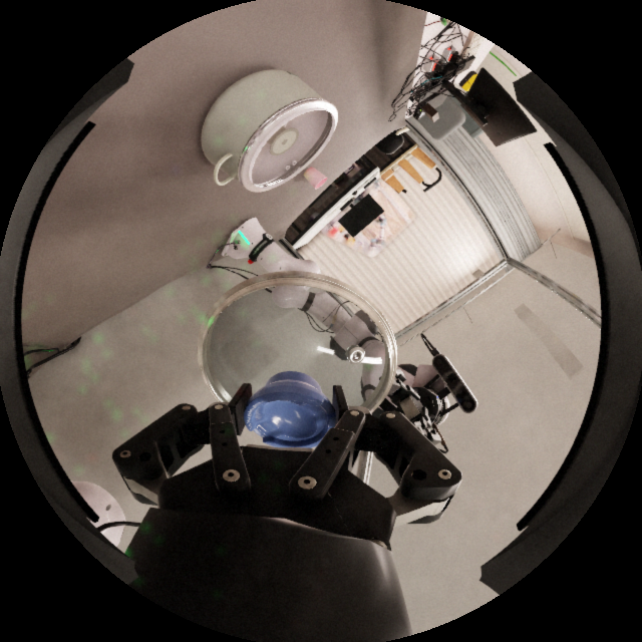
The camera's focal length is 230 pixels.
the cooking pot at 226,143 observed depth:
264 mm
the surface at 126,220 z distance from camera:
301 mm
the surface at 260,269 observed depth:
1211 mm
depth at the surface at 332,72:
306 mm
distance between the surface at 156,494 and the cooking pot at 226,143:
422 mm
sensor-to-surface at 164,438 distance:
77 mm
